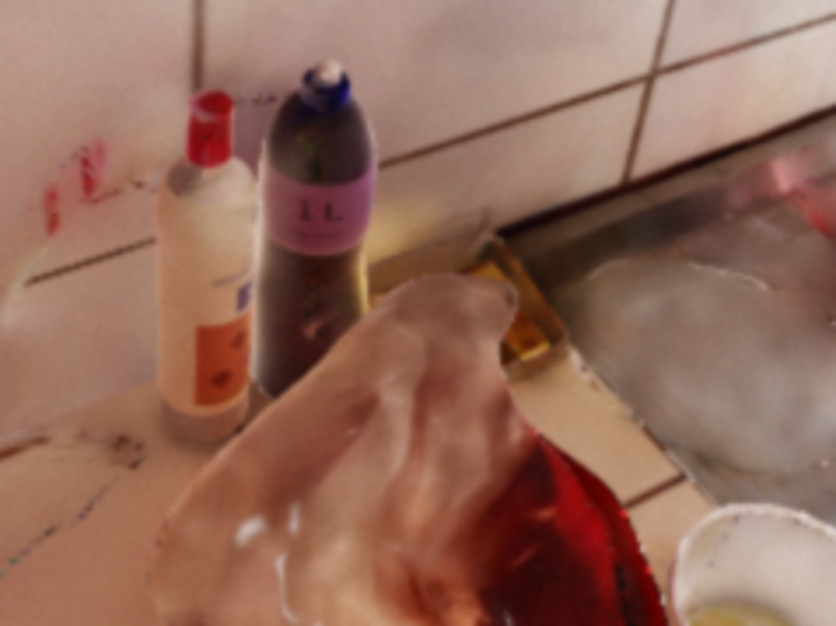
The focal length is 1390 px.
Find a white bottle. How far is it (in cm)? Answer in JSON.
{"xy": [194, 253], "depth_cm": 76.1}
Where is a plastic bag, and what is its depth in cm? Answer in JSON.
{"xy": [400, 596], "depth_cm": 68.1}
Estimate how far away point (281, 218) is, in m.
0.802
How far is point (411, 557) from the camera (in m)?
0.703
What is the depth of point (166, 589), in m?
0.659
